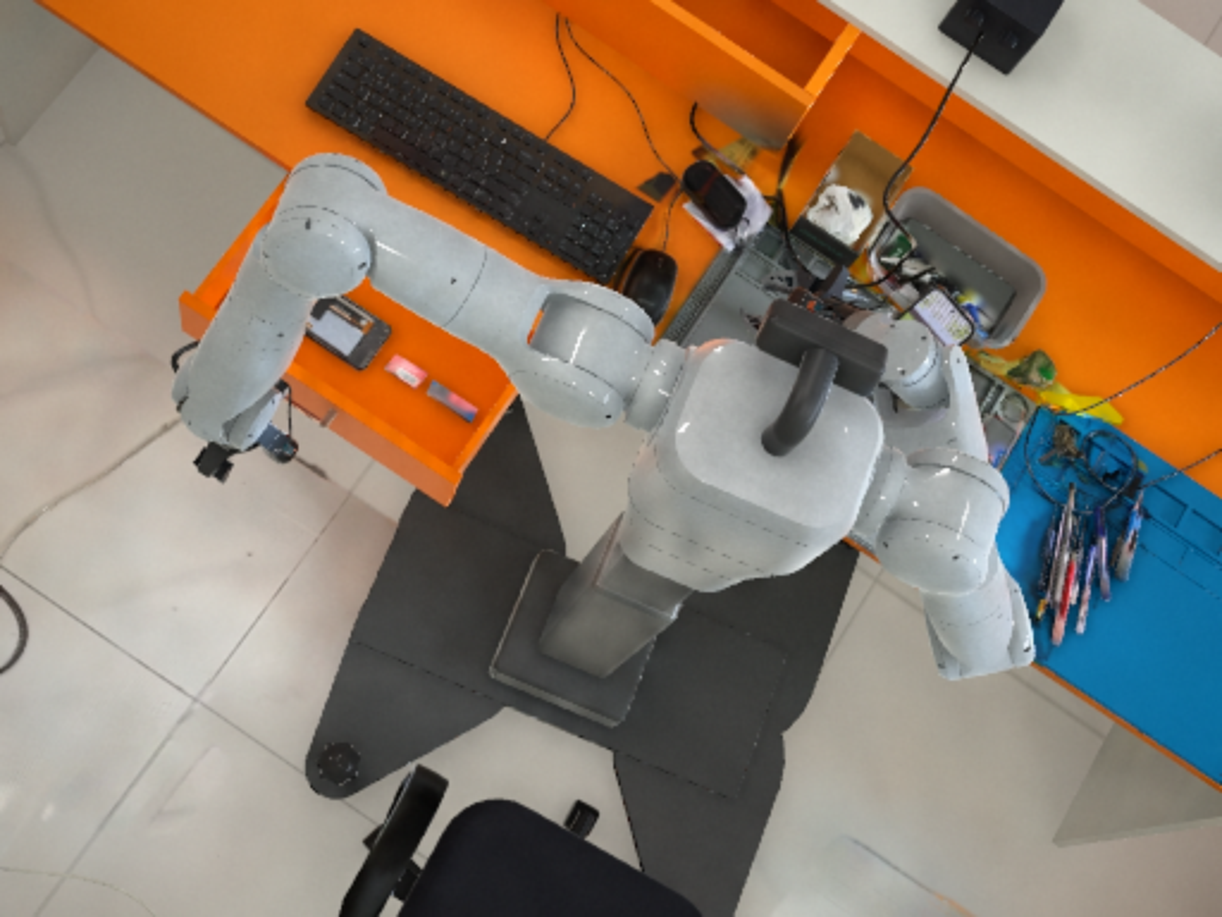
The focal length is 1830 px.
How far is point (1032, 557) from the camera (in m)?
2.333
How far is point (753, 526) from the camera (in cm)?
178.3
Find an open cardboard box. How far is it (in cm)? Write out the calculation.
Pixel: (860, 180)
Endpoints: (818, 252), (885, 148)
Span in the image = sqrt((885 - 818)**2 + (252 - 148)**2) = 124 px
Actual span ~ 16.5 cm
Distance from the camera = focal length * actual span / span in the image = 1830 * 16.5 / 124 = 243.5 cm
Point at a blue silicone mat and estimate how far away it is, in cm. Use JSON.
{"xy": [1161, 677], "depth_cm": 232.2}
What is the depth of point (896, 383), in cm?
201.9
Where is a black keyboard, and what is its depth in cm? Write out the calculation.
Pixel: (504, 151)
Endpoints: (329, 66), (629, 246)
Span in the image = sqrt((629 - 329)**2 + (246 - 66)**2) = 350 px
Actual span ~ 44.4 cm
Distance from the camera = focal length * actual span / span in the image = 1830 * 44.4 / 350 = 232.1 cm
